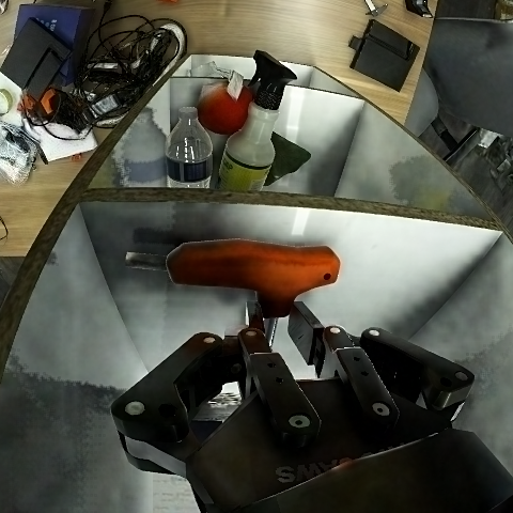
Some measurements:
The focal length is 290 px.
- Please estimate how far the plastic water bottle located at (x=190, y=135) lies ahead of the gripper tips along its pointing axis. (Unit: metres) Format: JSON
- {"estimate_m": 0.228}
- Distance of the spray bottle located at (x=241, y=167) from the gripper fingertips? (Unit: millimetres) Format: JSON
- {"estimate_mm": 245}
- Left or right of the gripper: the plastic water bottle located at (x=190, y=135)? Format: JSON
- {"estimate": "left"}
